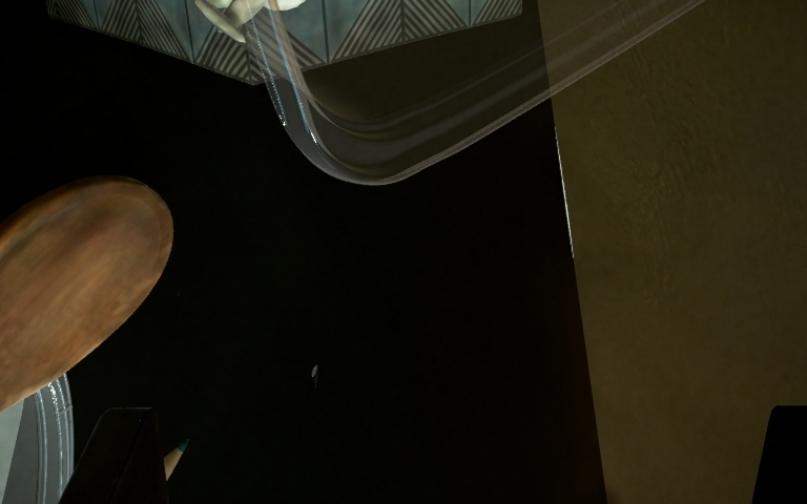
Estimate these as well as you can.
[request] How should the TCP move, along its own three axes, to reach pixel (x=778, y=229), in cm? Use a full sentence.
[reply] Move the gripper 18.6 centimeters to the right, 11.4 centimeters down and 31.9 centimeters forward.
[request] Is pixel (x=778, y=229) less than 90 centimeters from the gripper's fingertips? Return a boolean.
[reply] True
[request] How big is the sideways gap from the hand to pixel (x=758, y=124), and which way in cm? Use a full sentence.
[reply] The arm's lateral step to align the jaws with pixel (x=758, y=124) is 16.5 centimeters to the right.
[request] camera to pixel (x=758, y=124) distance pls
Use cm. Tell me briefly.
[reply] The range from the camera to pixel (x=758, y=124) is 45.3 centimeters.
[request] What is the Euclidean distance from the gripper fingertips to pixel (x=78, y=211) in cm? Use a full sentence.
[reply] The gap between the jaw tips and pixel (x=78, y=211) is about 14.9 centimeters.
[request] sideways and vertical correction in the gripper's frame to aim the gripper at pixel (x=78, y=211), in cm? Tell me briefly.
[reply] You'd move 9.7 centimeters to the left and 1.5 centimeters down.
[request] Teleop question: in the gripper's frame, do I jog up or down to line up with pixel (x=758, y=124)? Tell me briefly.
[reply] It's down in the gripper's frame.
